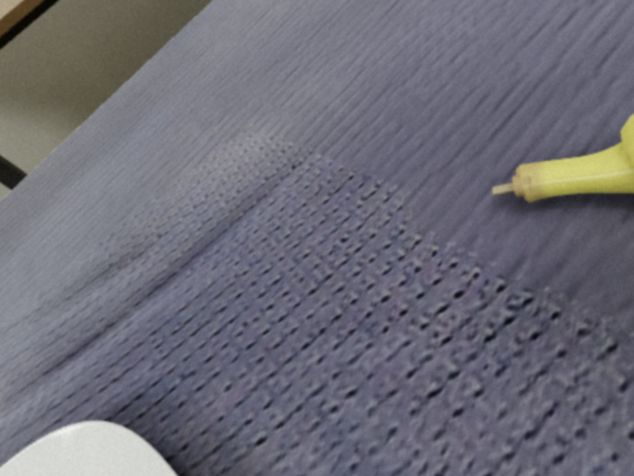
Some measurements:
1. Find the depth of the surface at (381, 430). Measure in cm.
Estimated at 17.8 cm.
2. What's the camera depth reading for the surface at (483, 440)? Measure in cm.
15.5 cm from the camera.
3. Could you estimate how far the surface at (178, 417) is from the camera? Measure in cm.
23.9 cm.
4. Check whether the distance from the camera to the surface at (587, 143) exceeds 36 cm. Return a boolean.
False
